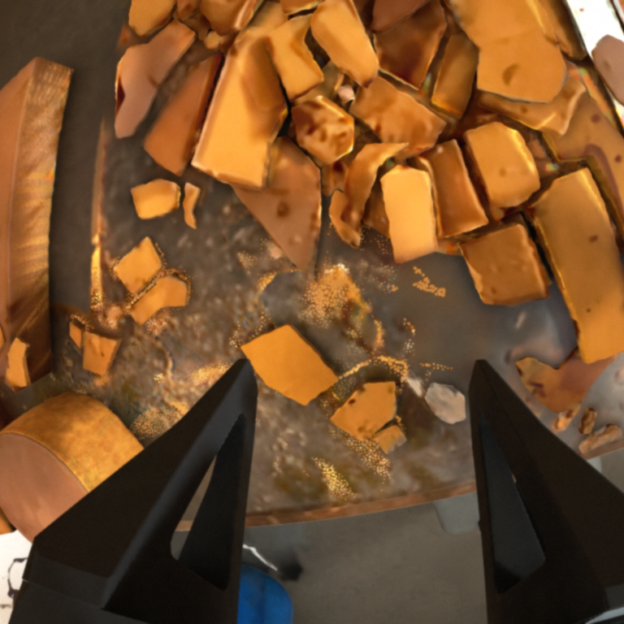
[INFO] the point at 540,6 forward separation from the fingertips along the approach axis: 15.5 centimetres
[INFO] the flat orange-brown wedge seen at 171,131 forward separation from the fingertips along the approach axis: 19.0 centimetres
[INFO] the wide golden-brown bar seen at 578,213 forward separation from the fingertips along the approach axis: 13.6 centimetres
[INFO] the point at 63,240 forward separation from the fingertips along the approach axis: 16.0 centimetres
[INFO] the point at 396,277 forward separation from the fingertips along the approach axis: 14.1 centimetres
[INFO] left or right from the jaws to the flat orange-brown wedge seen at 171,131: left
